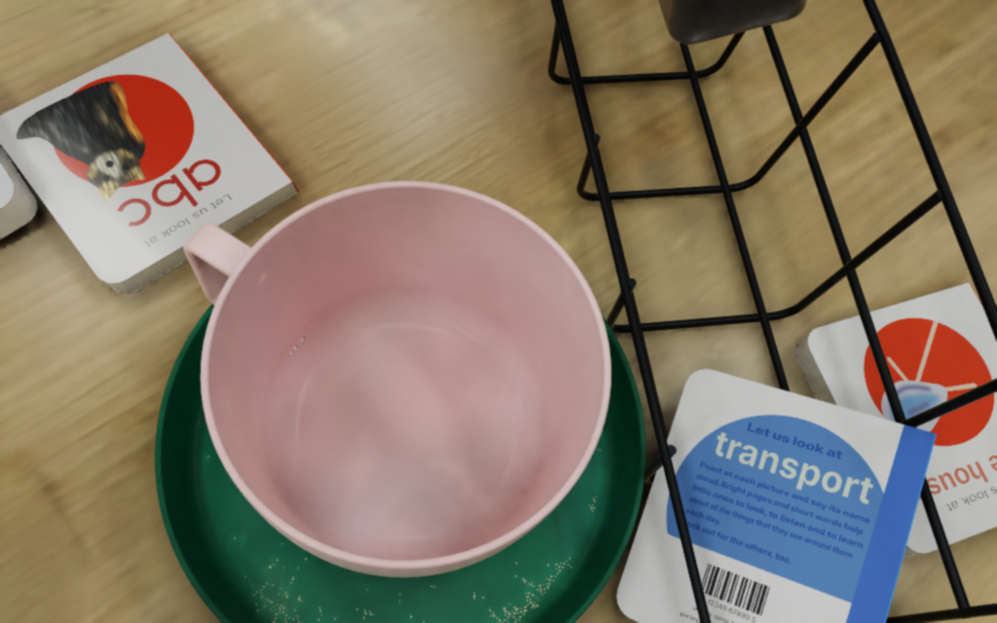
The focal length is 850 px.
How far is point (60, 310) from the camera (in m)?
0.352
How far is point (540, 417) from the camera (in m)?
0.337
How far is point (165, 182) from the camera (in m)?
0.365
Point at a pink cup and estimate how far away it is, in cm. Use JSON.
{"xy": [413, 334], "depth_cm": 35.3}
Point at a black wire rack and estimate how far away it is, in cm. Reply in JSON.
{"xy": [621, 265], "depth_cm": 32.8}
